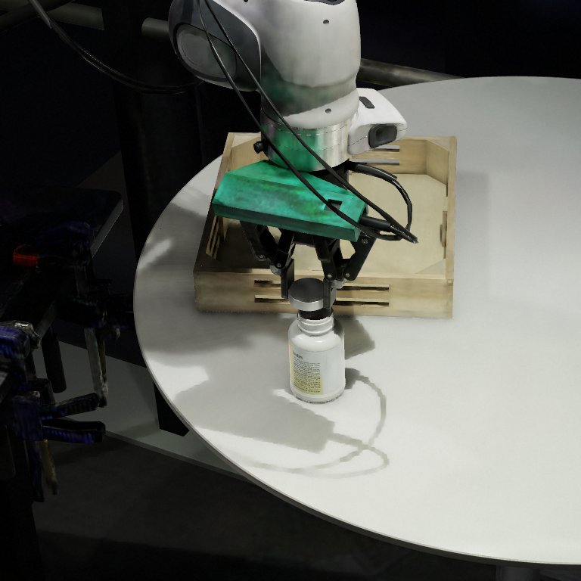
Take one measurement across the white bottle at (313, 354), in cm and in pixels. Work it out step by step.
Real span: about 5.5 cm
Edges: (289, 356), (344, 353)
Span in pixels = sqrt((344 - 289)^2 + (356 - 353)^2) = 55 px
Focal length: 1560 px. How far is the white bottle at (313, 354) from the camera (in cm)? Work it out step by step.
Depth = focal length * real span / span in pixels = 1560 * 5.5 / 55 = 156.0 cm
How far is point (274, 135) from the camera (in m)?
1.39
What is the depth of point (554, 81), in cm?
212.4
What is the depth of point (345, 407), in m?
1.59
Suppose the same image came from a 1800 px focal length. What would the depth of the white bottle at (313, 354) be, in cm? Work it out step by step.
Depth = focal length * real span / span in pixels = 1800 * 5.5 / 55 = 180.0 cm
